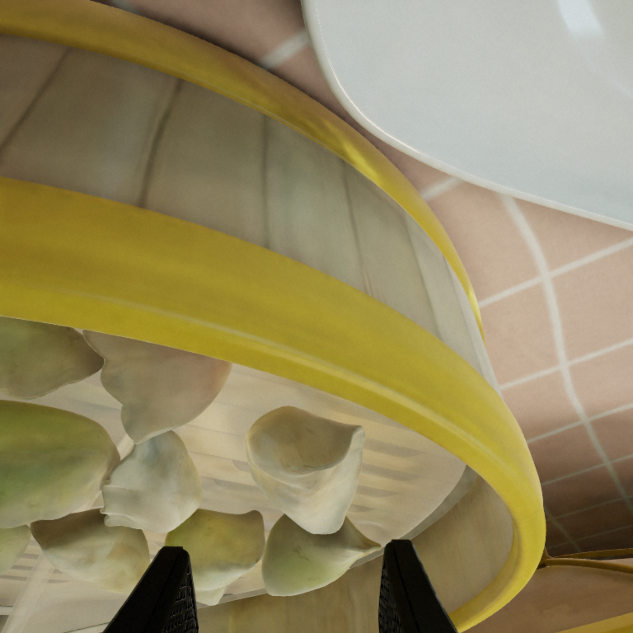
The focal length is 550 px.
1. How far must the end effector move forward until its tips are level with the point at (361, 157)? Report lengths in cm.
2.9 cm.
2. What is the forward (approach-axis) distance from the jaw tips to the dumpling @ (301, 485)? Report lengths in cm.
1.2 cm.
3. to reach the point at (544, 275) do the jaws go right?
Yes.
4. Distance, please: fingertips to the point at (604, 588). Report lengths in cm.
18.2 cm.
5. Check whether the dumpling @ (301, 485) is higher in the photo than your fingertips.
Yes.
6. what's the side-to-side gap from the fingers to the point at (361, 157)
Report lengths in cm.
1.5 cm to the right.
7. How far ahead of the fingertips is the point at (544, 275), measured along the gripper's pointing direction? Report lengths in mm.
64 mm.
